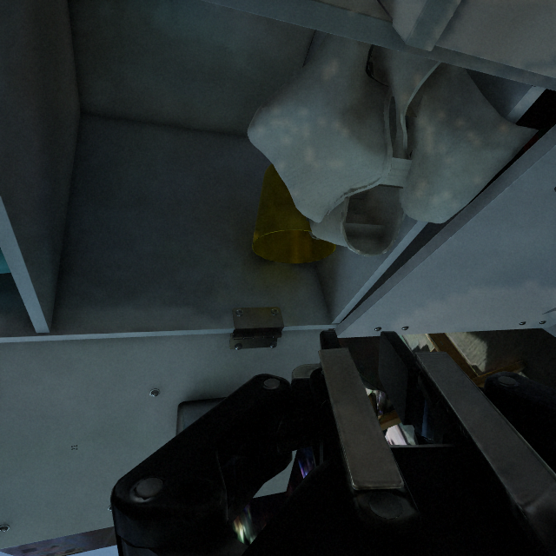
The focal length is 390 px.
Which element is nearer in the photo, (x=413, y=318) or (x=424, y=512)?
(x=424, y=512)

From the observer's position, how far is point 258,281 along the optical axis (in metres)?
0.368

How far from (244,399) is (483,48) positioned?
158 millimetres

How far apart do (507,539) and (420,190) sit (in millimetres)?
189

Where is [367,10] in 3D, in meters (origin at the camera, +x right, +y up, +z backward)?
(0.033, 0.099, -0.143)

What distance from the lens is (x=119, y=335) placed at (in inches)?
11.96

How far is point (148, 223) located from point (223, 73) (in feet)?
0.627

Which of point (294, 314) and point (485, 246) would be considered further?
point (294, 314)

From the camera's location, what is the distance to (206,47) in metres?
0.396

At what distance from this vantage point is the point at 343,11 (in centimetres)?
13.8

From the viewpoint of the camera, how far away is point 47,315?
0.902 ft

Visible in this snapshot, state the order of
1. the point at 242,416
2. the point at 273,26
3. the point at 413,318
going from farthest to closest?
1. the point at 273,26
2. the point at 413,318
3. the point at 242,416

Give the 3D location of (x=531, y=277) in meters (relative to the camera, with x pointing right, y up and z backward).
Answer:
(0.208, 0.000, -0.317)

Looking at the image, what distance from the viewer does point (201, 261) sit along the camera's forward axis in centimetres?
36.1

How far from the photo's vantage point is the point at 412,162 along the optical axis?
0.767ft

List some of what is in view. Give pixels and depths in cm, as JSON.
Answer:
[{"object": "white cloth", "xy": [309, 139], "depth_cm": 25.4}]

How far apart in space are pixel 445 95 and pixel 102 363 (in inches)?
12.18

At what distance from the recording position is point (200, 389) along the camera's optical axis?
36.4 cm
